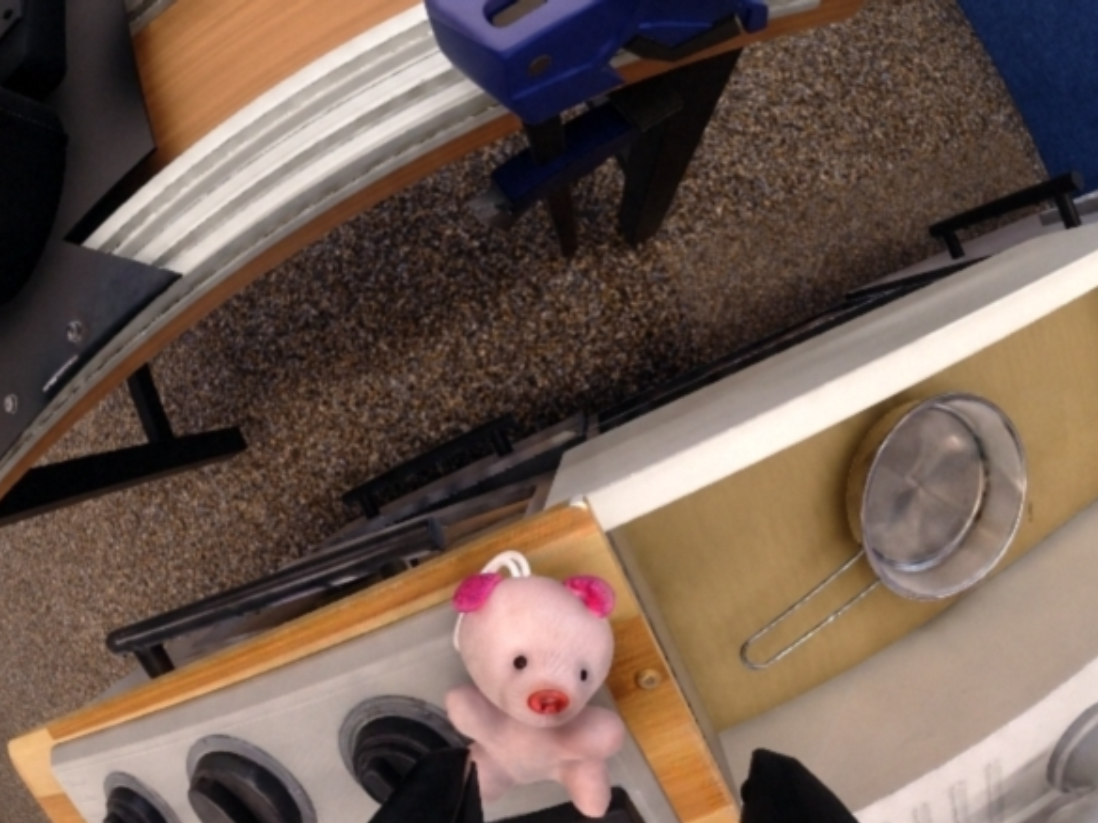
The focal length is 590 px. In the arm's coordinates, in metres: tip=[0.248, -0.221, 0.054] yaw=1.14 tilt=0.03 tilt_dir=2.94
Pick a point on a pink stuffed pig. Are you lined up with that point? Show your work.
Pink stuffed pig: at (517, 630)
Where the gripper would land: (607, 644)
Offset right in the image: about -0.022 m
Offset up in the image: about 0.023 m
Image right, in the arm's axes = (cos(yaw), sin(yaw)) = (cos(1.14), sin(1.14)) = (0.418, 0.909)
Image up, in the arm's axes = (-sin(yaw), cos(yaw)) = (-0.909, 0.418)
Move = offset right * image right + offset up * image up = -0.022 * (0.418, 0.909) + 0.023 * (-0.909, 0.418) = (-0.030, -0.010) m
Target = tip + move = (0.248, -0.221) + (-0.030, -0.010) = (0.218, -0.231) m
Distance to move = sqrt((-0.030)^2 + (-0.010)^2) = 0.032 m
Lined up (within 0.02 m)? 0.032 >= 0.02, so no
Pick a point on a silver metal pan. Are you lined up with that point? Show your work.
Silver metal pan: at (903, 498)
Where the gripper would land: (607, 644)
Offset right in the image: about 0.146 m
Offset up in the image: about 0.022 m
Image right, in the arm's axes = (cos(yaw), sin(yaw)) = (cos(1.14), sin(1.14)) = (0.418, 0.909)
Image up, in the arm's axes = (-sin(yaw), cos(yaw)) = (-0.909, 0.418)
Move = offset right * image right + offset up * image up = 0.146 * (0.418, 0.909) + 0.022 * (-0.909, 0.418) = (0.041, 0.142) m
Target = tip + move = (0.248, -0.221) + (0.041, 0.142) = (0.289, -0.079) m
Distance to move = sqrt(0.041^2 + 0.142^2) = 0.148 m
Lined up (within 0.02 m)? 0.148 >= 0.02, so no
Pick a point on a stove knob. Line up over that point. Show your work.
Stove knob: at (234, 799)
Where the gripper would land: (607, 644)
Offset right in the image: about -0.132 m
Offset up in the image: about -0.062 m
Image right, in the arm's axes = (cos(yaw), sin(yaw)) = (cos(1.14), sin(1.14)) = (0.418, 0.909)
Image up, in the arm's axes = (-sin(yaw), cos(yaw)) = (-0.909, 0.418)
Move = offset right * image right + offset up * image up = -0.132 * (0.418, 0.909) + (-0.062) * (-0.909, 0.418) = (0.001, -0.146) m
Target = tip + move = (0.248, -0.221) + (0.001, -0.146) = (0.249, -0.367) m
Distance to move = sqrt(0.001^2 + (-0.146)^2) = 0.146 m
Lined up to begin with (within 0.02 m)? 0.146 >= 0.02, so no
